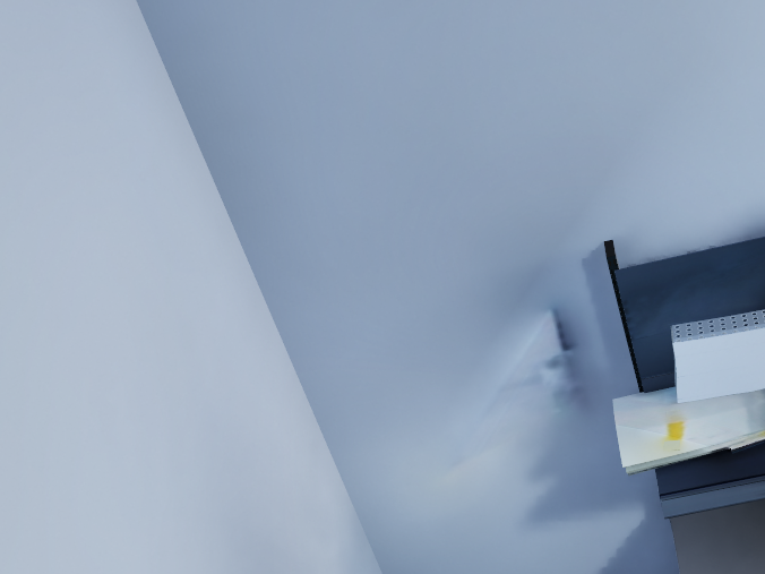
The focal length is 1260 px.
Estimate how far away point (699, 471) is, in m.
2.68
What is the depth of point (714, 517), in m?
3.05
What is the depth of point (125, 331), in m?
2.02
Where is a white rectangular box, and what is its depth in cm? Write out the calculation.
Pixel: (742, 354)
Edge pixels: (718, 318), (730, 395)
Size in the image = sqrt((730 - 718)^2 + (395 - 318)^2) = 78 px
True size ≈ 17.8 cm
Depth = focal length * true size / size in the image = 1260 * 17.8 / 78 = 287.5 cm
